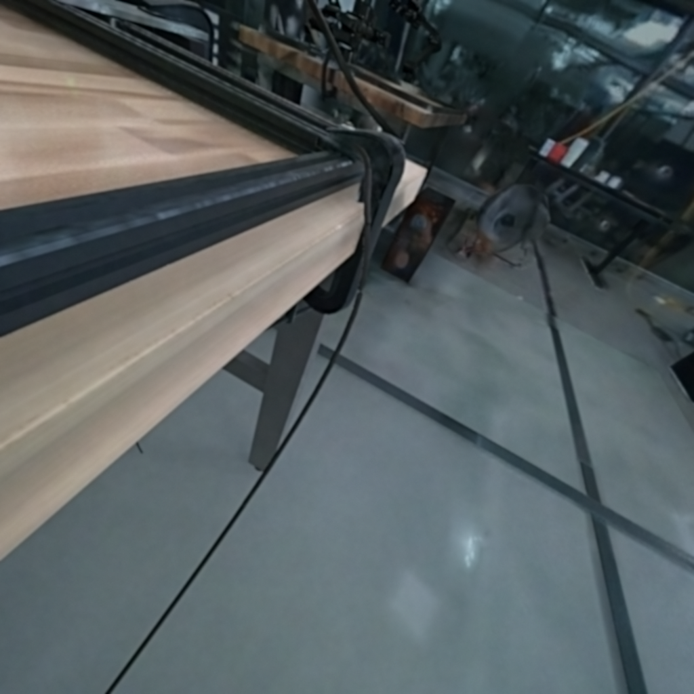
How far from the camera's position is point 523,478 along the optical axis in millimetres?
1216

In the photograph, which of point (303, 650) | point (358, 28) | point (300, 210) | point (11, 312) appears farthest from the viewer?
point (358, 28)

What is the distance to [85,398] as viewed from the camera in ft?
0.239

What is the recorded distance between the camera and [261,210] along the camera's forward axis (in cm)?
14.9

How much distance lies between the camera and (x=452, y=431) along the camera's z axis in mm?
1267

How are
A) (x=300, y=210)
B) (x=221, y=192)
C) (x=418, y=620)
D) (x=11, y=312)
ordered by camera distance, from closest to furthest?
(x=11, y=312) < (x=221, y=192) < (x=300, y=210) < (x=418, y=620)

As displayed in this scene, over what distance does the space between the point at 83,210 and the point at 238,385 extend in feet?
3.510

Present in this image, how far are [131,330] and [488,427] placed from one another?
1482 millimetres

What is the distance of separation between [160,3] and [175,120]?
0.919ft

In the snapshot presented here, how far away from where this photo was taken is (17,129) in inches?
5.56

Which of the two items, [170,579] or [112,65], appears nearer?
[112,65]

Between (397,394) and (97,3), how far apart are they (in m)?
1.214

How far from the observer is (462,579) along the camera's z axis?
0.891 metres

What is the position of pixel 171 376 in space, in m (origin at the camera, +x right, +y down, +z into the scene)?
(-0.058, 0.010, 0.101)

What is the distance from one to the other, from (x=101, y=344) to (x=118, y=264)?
28 millimetres

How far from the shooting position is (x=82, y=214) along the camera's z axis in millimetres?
88

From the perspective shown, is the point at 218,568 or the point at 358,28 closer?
the point at 218,568

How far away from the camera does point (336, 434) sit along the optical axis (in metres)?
1.085

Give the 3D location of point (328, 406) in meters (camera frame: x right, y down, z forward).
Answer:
(-0.071, 0.228, 1.153)

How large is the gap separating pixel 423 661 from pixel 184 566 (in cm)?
62.3

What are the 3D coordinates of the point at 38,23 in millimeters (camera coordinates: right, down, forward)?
(-274, -287, 269)

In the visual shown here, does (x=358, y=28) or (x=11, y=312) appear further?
(x=358, y=28)

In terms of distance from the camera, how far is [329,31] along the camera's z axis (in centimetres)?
20.4
